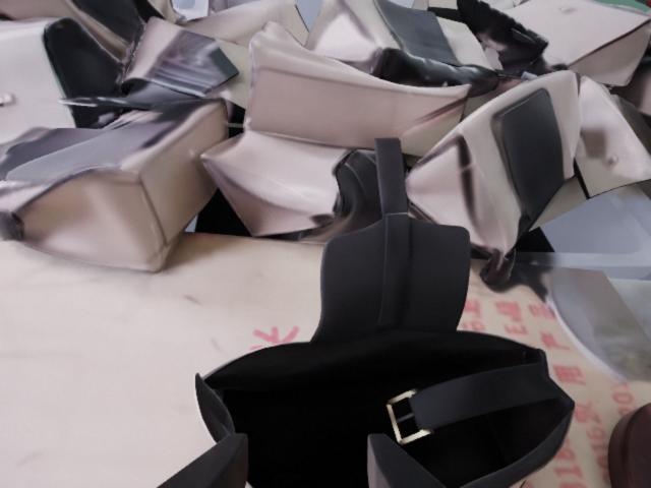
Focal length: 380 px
How far into the scene is the spot at (153,81), counting from the camera?
55.9 cm

What depth would a depth sensor at the camera report for the spot at (132,236)?
39.7 cm

closer one? the handbag at (71,190) / the spot at (234,446)
The spot at (234,446)

